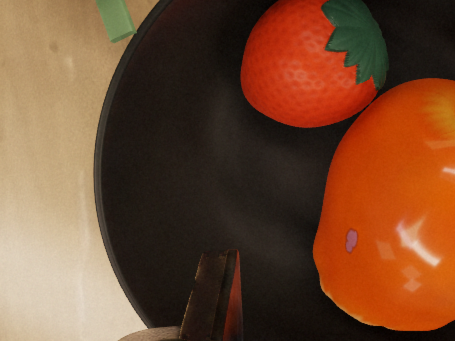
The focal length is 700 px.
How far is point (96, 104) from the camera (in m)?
0.267
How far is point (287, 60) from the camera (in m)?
0.218
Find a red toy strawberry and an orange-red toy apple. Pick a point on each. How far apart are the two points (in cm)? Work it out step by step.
Red toy strawberry: at (320, 33), depth ≈ 21.6 cm
Orange-red toy apple: at (438, 233), depth ≈ 20.5 cm
Difference in the image plane ≈ 6.9 cm
Depth difference = 21.6 - 20.5 = 1.1 cm
Distance = √(difference in the image plane² + depth difference²) = √(6.9² + 1.1²) = 7.0 cm
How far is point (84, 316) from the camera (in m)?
0.296
